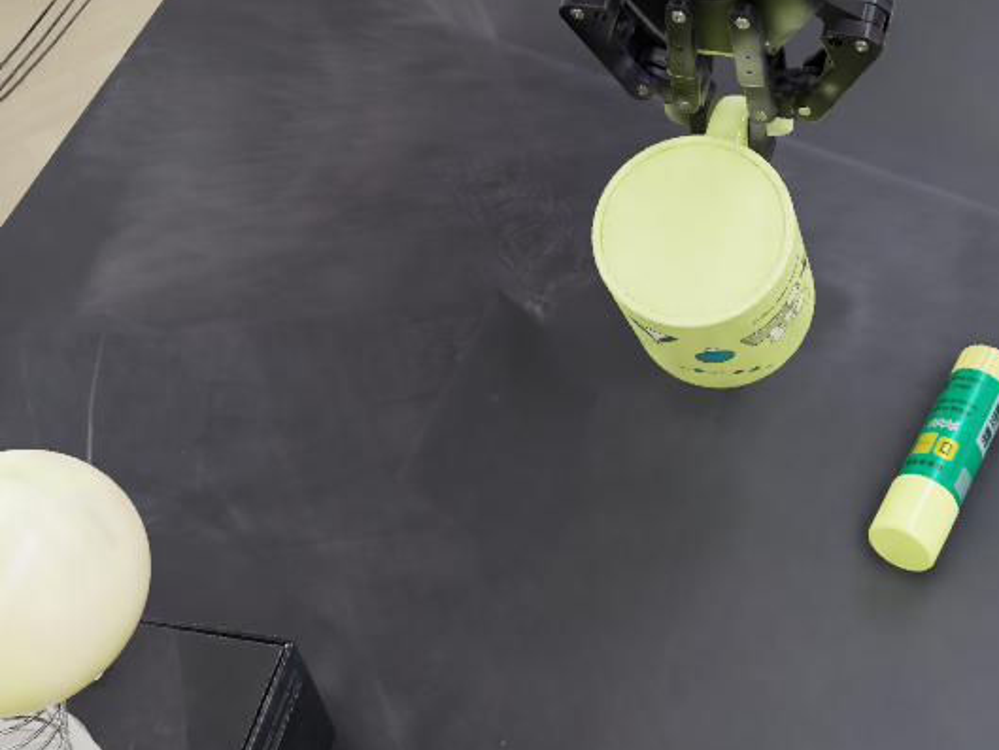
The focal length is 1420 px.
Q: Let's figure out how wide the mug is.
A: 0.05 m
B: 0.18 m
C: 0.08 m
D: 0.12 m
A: C
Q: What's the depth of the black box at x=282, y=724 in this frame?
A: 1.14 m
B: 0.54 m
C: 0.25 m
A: B
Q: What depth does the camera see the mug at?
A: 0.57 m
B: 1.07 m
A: A
